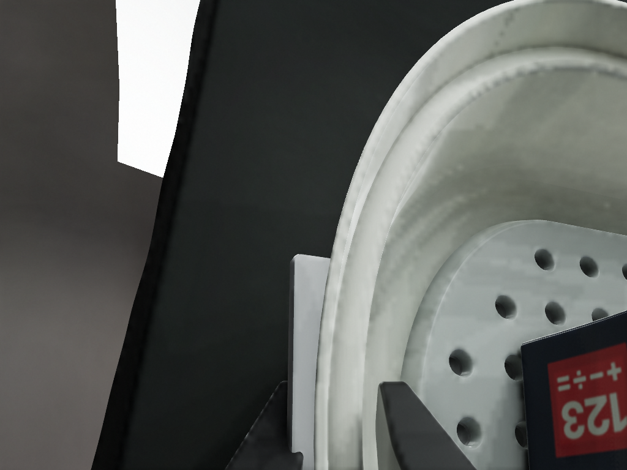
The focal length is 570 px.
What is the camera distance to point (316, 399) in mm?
72

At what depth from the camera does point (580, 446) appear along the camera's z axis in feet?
0.380

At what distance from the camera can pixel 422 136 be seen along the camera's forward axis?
11.4 cm

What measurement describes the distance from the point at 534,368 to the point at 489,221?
0.047 m

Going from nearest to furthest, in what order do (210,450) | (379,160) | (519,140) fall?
1. (379,160)
2. (210,450)
3. (519,140)

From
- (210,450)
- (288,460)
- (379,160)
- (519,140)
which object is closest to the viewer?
(288,460)

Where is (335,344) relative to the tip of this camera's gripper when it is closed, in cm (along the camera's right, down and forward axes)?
(0.0, -1.0, 0.0)

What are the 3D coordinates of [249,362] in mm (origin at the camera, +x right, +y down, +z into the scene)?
(-16, 32, 145)

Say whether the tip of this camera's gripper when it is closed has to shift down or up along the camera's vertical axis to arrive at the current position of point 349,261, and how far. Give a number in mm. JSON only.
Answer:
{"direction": "up", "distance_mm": 22}

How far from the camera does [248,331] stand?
14.8 centimetres

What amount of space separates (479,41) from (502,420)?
86mm

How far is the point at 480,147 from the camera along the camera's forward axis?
155 mm

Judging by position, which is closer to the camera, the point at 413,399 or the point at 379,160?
the point at 413,399

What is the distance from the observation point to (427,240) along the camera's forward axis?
15.3 centimetres

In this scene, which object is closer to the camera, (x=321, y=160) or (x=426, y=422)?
(x=426, y=422)

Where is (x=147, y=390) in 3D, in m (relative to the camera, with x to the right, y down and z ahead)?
(-0.039, 0.037, 0.134)

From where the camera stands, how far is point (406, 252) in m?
0.147

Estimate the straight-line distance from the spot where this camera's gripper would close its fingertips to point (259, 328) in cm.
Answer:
6.4

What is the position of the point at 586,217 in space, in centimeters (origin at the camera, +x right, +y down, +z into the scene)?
(8.6, -0.5, 17.9)

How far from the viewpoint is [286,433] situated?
7.2cm

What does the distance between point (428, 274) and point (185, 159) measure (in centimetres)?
7.6

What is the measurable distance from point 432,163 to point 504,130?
3.2 centimetres

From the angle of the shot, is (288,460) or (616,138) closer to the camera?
(288,460)

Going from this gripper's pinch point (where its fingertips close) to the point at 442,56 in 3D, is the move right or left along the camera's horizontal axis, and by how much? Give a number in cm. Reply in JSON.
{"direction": "right", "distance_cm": 2.2}

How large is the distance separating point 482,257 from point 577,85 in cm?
5.2

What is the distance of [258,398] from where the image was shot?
0.142 meters

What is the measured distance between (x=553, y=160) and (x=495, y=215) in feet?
0.084
